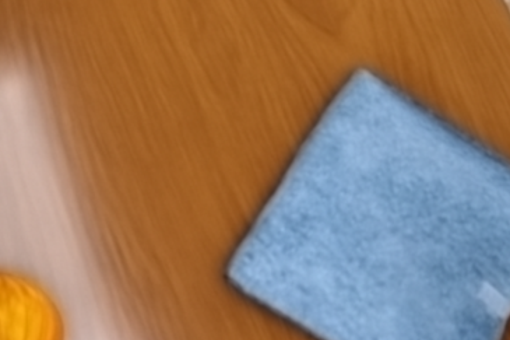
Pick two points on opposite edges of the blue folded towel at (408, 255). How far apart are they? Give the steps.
Real size ≈ 14.2 cm
Edges: (285, 175), (506, 319)
Apparent size = √((506 − 285)² + (319 − 175)²) = 264 px
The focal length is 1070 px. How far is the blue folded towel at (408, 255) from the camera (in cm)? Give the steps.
Depth = focal length × real size / apparent size = 1070 × 14.2 / 264 = 57.6 cm
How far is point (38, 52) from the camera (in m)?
0.606
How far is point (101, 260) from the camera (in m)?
0.568
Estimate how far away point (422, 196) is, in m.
0.593
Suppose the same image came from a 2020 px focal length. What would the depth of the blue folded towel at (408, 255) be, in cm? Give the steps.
Depth = focal length × real size / apparent size = 2020 × 14.2 / 264 = 108.7 cm
